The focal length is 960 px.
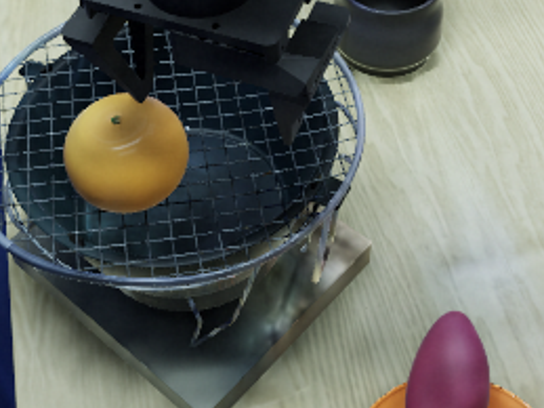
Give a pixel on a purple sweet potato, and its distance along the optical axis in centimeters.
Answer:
[448, 371], 65.4 centimeters

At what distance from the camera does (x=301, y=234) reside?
22.83 inches

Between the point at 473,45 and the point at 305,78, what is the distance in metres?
0.525

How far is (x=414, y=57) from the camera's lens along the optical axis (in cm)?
87.5

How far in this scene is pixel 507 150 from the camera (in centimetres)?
84.8

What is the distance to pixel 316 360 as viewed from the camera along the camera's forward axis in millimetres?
736

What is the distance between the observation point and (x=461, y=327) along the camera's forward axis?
0.666 m

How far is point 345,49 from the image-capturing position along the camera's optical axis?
0.886 m

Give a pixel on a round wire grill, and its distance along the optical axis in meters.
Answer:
(297, 238), 0.579 meters

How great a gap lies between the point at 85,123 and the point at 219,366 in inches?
8.77

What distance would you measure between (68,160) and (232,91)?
0.677ft

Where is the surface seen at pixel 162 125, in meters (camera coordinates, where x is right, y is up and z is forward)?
(-0.065, 0.047, 0.574)

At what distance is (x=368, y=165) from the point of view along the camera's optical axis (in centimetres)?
84.3

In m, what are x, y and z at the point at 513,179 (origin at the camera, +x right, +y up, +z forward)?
(0.208, 0.021, 0.829)

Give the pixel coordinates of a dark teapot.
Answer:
[387, 26]

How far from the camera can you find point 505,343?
0.739 metres
